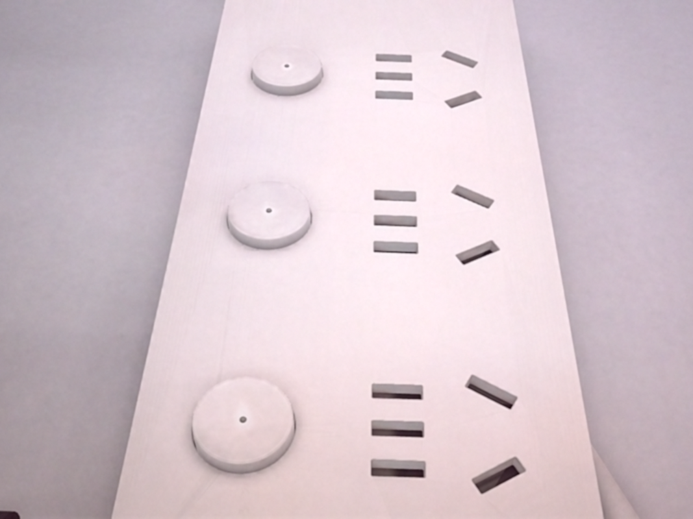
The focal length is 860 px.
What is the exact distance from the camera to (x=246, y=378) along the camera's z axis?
12.9 cm

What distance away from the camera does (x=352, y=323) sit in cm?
13.9

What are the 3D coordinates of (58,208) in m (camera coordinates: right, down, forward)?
(-0.065, -0.012, 0.197)

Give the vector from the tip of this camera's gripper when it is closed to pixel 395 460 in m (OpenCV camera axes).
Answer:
(0.004, -0.009, 0.012)

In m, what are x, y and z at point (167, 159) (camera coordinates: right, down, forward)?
(-0.043, -0.024, 0.209)

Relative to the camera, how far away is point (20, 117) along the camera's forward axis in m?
0.22

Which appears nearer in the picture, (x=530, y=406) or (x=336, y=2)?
(x=530, y=406)

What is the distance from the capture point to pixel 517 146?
168 mm

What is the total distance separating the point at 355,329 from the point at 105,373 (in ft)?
0.19

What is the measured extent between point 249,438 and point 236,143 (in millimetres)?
66

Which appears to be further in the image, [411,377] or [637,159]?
[637,159]

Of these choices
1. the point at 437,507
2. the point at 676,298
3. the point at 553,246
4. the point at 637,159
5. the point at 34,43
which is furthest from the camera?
the point at 34,43

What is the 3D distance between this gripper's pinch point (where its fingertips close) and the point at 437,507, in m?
0.01

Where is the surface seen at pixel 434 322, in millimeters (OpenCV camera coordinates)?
(14, 10, 139)

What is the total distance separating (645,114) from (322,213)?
0.366 feet

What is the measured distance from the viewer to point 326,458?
0.12m

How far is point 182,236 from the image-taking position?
0.493ft

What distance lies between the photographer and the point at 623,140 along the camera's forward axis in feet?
0.71

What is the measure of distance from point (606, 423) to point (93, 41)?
16.9cm

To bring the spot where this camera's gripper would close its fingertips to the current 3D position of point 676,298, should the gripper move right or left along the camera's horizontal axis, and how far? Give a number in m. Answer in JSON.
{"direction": "right", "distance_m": 0.067}

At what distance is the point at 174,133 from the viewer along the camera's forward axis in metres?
0.21

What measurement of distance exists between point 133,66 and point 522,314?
0.14m

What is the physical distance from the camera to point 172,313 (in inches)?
5.48

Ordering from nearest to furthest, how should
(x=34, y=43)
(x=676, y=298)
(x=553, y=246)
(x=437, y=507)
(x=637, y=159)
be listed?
1. (x=437, y=507)
2. (x=553, y=246)
3. (x=676, y=298)
4. (x=637, y=159)
5. (x=34, y=43)

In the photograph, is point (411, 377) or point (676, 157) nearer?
point (411, 377)

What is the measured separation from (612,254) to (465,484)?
0.09m
